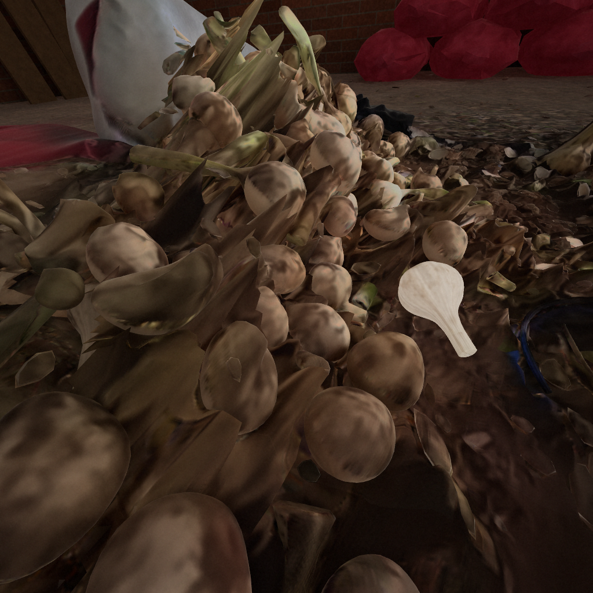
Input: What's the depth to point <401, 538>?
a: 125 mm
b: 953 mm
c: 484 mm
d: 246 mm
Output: a
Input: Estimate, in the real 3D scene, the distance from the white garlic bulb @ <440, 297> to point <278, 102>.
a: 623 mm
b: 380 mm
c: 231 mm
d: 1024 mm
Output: c
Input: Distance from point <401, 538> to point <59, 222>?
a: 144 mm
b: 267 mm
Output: b
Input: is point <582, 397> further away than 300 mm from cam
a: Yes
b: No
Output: b
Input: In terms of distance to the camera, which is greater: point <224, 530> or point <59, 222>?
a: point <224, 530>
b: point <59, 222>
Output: b
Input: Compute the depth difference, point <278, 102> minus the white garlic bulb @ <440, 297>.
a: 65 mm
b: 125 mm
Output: a
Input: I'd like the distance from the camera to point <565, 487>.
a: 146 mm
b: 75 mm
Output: a
